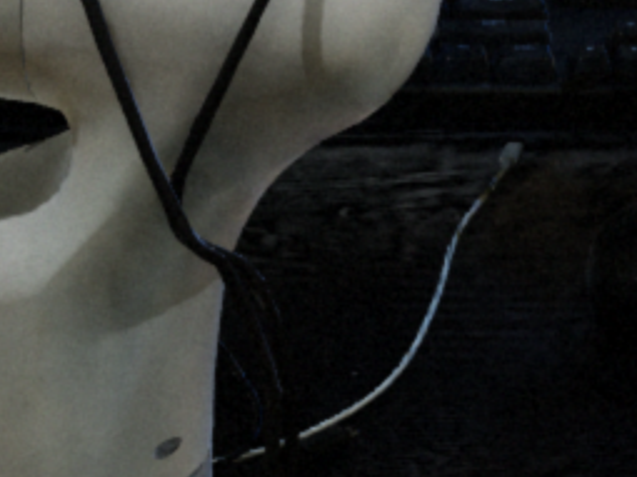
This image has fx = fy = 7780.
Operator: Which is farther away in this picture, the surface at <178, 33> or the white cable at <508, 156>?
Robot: white cable at <508, 156>
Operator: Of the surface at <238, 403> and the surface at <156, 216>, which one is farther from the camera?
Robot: surface at <238, 403>
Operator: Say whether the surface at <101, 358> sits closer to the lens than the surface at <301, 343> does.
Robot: Yes
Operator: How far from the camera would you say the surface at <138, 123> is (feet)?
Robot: 8.3
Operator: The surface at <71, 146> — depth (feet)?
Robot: 8.6
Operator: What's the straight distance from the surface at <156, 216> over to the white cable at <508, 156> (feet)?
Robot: 2.4
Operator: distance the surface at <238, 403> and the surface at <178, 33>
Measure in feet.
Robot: 2.0
